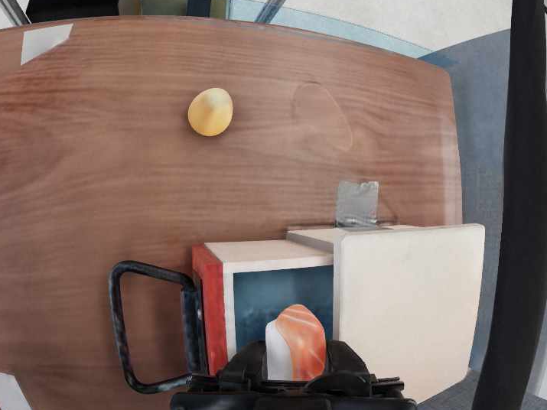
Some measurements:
Less than 8.3cm between the lens and the spot at <35, 47>? Yes or no?
Answer: No
Along the viewing direction, how far away is the wooden drawer cabinet seen at <400, 280> in centimeters?
Answer: It's about 18.5cm away.
Estimate depth: the spot at <467, 307>. I need it in centimeters.
Answer: Somewhere near 21.2cm.
Is the distance from the camera to the spot at <223, 206> smaller than the distance from the camera to the egg shaped toy seen at <213, 109>? Yes or no?
Answer: No
Tell me the distance between the camera and the red fronted wooden drawer seen at <202, 313>. I need it in centimeters.
Answer: It's roughly 17.7cm from the lens.
